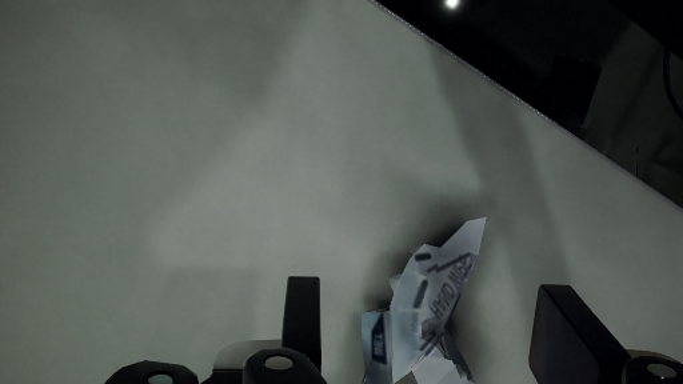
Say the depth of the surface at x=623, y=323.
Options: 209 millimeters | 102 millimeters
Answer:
209 millimeters
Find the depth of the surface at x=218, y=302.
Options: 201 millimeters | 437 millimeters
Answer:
201 millimeters
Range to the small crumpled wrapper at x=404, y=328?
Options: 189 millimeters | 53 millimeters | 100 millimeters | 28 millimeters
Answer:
189 millimeters
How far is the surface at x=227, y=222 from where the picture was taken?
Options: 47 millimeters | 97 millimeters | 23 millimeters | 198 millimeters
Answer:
198 millimeters
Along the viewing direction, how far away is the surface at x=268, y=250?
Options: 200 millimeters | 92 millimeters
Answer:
200 millimeters
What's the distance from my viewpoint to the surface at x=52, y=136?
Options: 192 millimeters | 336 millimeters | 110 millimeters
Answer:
192 millimeters
